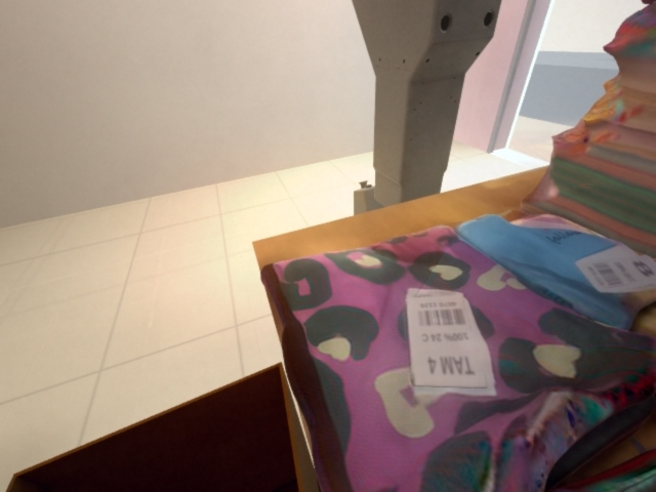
How far into the scene is the light blue shirt at 576,276, counting from the camera? Use metres. Answer: 0.222
How far away from the viewer does the spot at 622,226 sit? Use metres. Answer: 0.274
What is the direct line distance between the light blue shirt at 576,276 and the spot at 625,317? Use metres. Answer: 0.042
